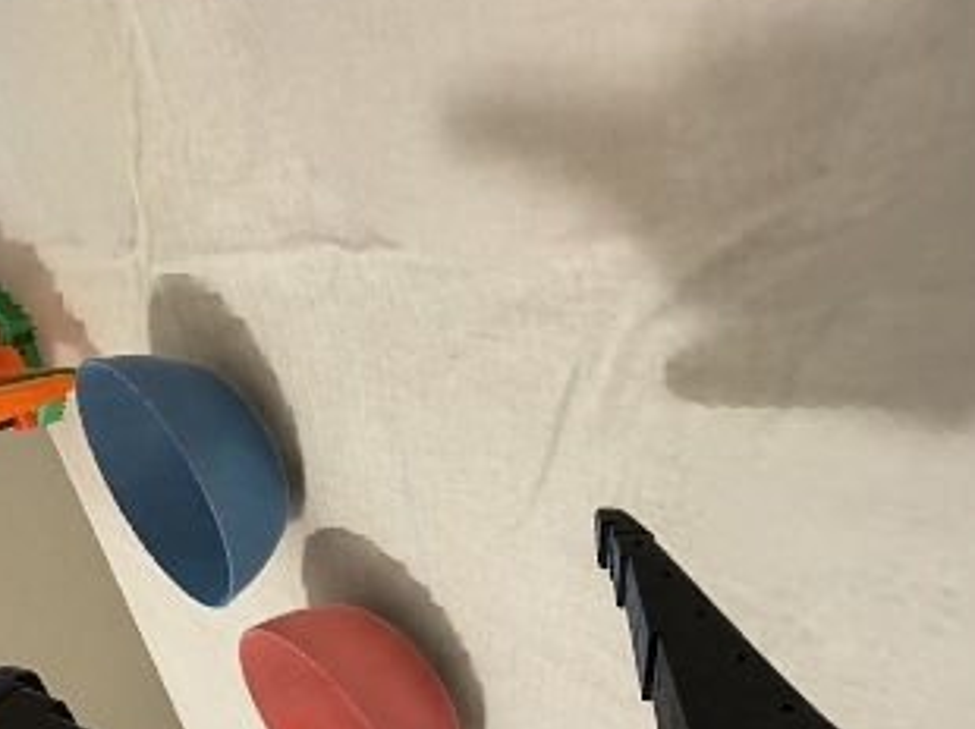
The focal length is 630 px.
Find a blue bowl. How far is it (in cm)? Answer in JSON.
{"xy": [174, 494], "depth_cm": 34.7}
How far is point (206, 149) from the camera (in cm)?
23.9
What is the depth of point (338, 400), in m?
0.25
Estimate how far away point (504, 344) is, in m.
0.18
